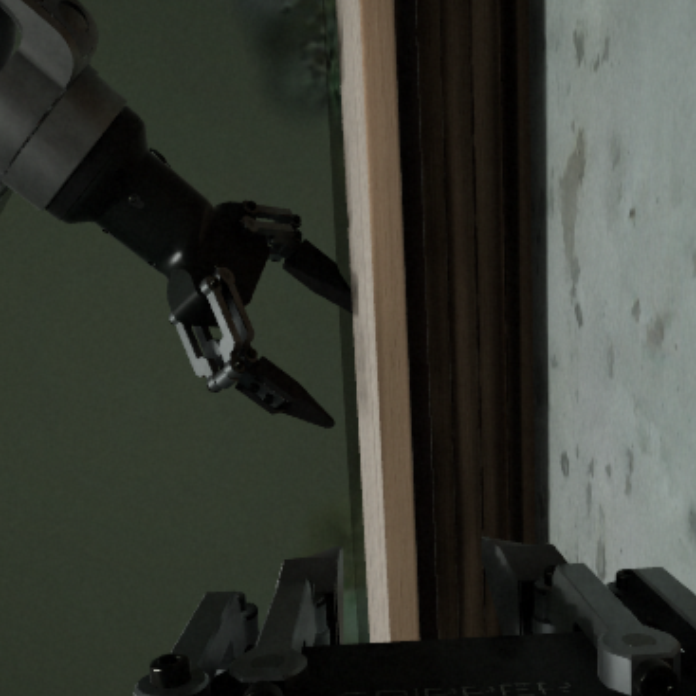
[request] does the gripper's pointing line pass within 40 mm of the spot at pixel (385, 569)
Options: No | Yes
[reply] No
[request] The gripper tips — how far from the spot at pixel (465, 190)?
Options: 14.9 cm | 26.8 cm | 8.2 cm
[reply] 26.8 cm
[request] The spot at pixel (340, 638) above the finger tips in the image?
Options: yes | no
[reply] no
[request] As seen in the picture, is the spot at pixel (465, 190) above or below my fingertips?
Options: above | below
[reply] above
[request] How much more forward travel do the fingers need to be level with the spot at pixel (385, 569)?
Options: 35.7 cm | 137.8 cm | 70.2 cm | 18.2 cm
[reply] 18.2 cm
